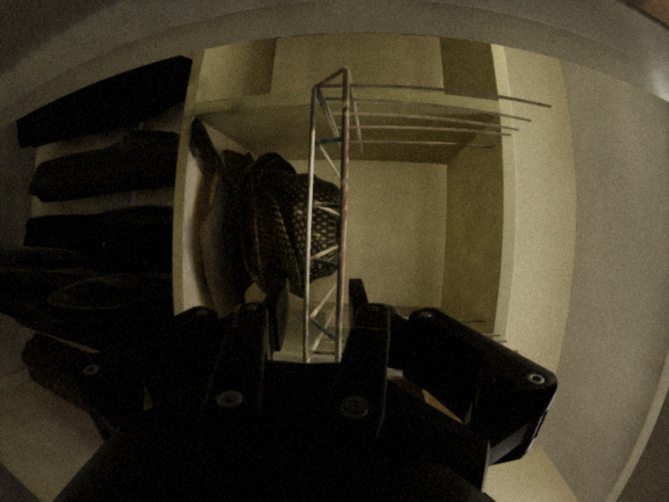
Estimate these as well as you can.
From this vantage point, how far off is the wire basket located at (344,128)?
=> Around 20.4 cm
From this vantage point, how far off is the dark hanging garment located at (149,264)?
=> Around 63.6 cm
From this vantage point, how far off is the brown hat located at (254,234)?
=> Around 39.7 cm
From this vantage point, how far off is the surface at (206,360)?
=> Around 10.6 cm
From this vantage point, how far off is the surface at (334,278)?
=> Around 67.1 cm
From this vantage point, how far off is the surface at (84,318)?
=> Around 43.7 cm
